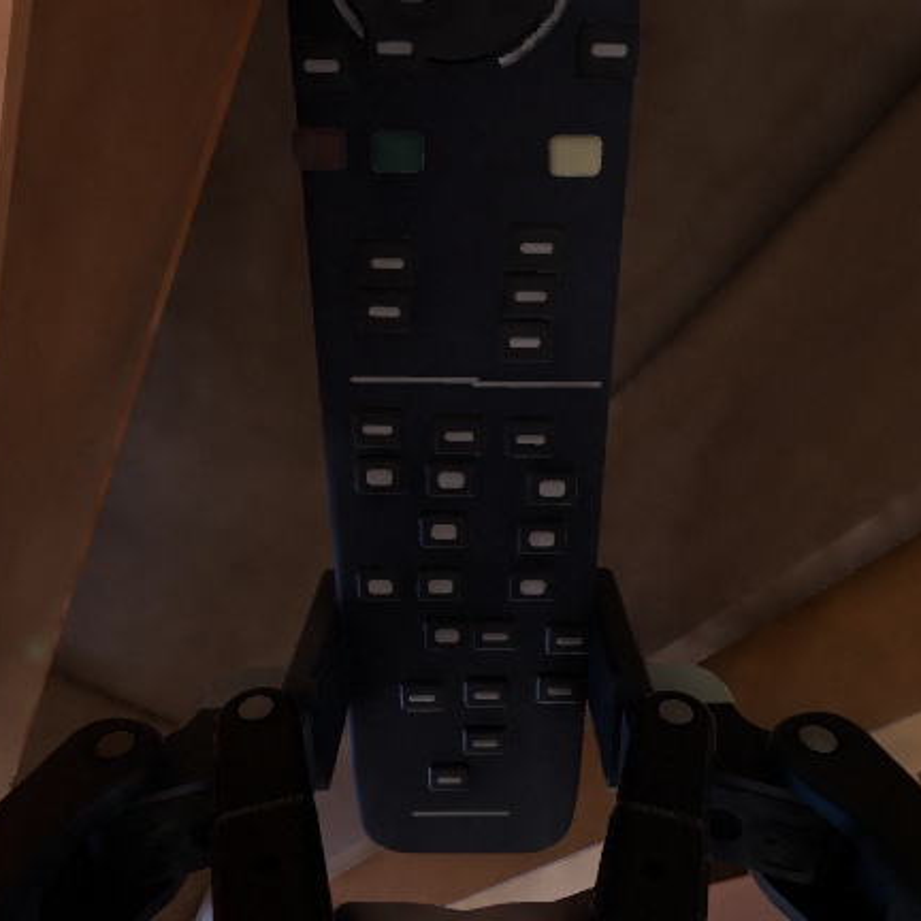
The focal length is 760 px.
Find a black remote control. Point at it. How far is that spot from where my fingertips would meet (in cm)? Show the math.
Where the fingertips would meet: pixel (467, 602), depth ≈ 15.8 cm
Black remote control: pixel (442, 561), depth ≈ 13.2 cm
Ahead = object depth − fingertip depth = 13.2 − 15.8 = -2.6 cm
Right of the fingertips ≈ -0.4 cm
Down from the fingertips ≈ -1.2 cm
Total distance = √(ahead² + right² + down²) = √((-2.6)² + (-0.4)² + (-1.2)²) = 2.9 cm
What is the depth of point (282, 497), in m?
0.395
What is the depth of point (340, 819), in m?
0.353
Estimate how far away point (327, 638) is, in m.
0.129
